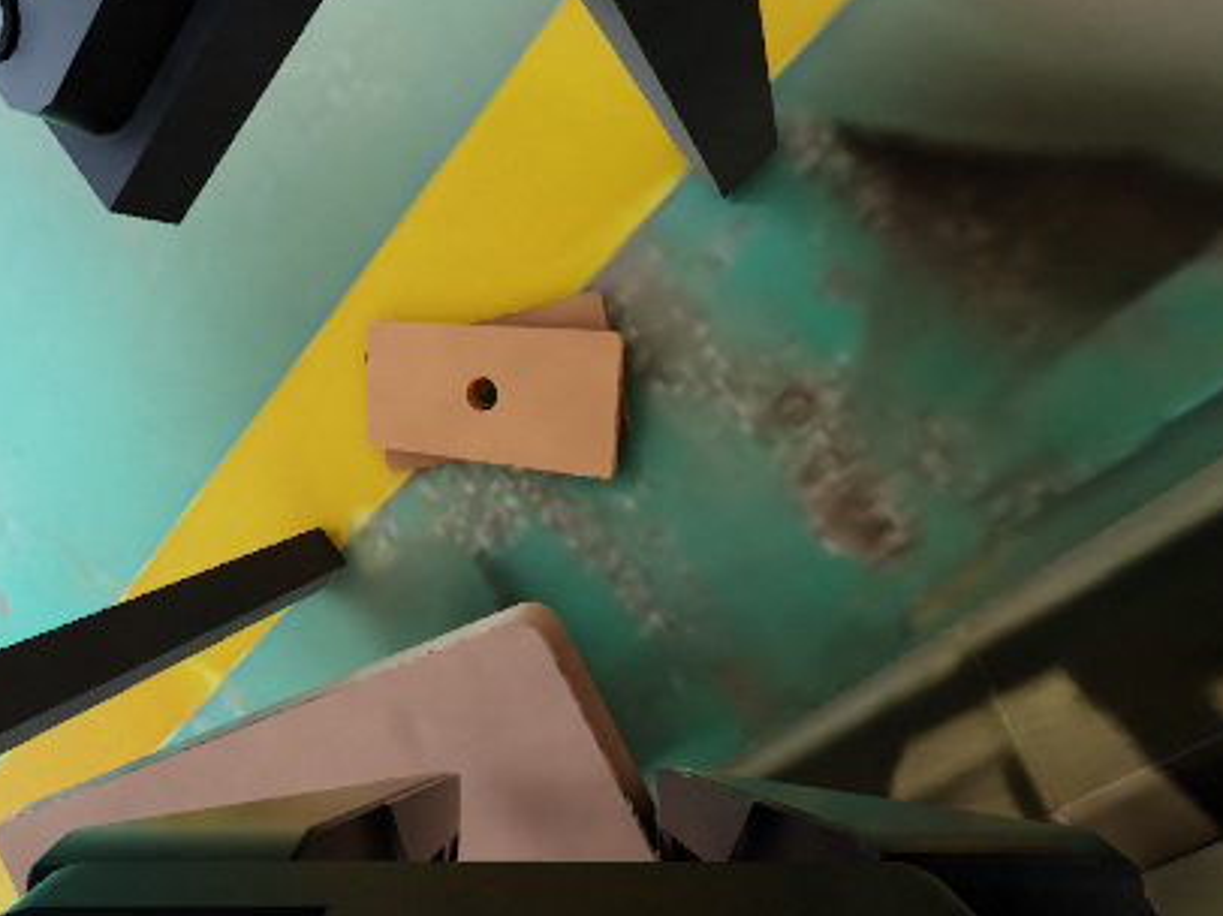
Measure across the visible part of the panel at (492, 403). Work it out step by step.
Physical size ≈ 10.0 cm
Endpoints: (490, 463), (496, 325)
Apparent size = √((496 - 490)² + (463 - 325)²) = 138 px
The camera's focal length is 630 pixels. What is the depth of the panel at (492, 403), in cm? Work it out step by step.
Distance from the camera = focal length · physical size / apparent size = 630 · 10.0 / 138 = 45.7 cm
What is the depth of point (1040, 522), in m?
0.353
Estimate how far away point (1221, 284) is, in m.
0.314
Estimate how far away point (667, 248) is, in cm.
41.6
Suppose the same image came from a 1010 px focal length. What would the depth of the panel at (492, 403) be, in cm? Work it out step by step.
Distance from the camera = focal length · physical size / apparent size = 1010 · 10.0 / 138 = 73.2 cm
